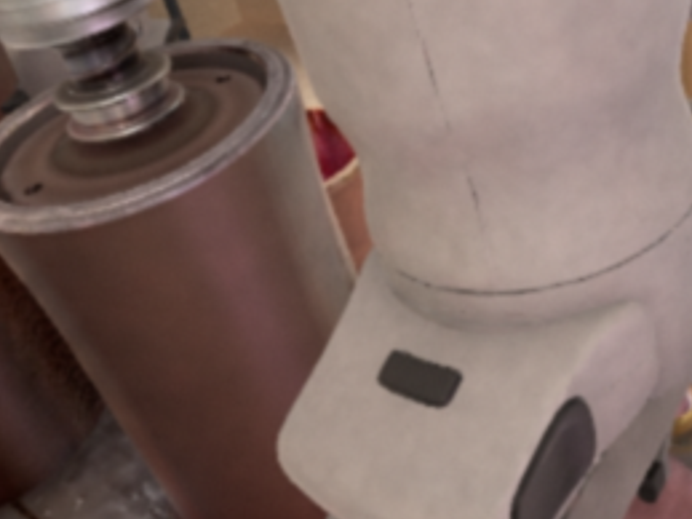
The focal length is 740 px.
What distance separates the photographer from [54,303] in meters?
0.278

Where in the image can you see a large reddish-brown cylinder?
(212,343)

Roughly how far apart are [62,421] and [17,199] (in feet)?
0.652

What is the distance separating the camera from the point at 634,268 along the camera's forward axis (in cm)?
15.7

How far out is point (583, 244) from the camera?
0.499 feet

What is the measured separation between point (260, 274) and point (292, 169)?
4.0 centimetres

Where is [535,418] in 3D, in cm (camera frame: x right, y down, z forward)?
(3.9, 3.3, 15.3)

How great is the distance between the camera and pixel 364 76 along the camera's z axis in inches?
5.51

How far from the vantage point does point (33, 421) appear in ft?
1.372

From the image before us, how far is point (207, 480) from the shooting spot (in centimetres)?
33.2

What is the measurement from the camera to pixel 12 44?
0.251 metres

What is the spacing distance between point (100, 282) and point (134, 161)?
0.046 meters

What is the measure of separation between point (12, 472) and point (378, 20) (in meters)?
0.377

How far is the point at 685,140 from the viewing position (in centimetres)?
15.9

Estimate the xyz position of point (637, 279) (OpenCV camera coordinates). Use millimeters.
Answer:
(64, 4, 159)
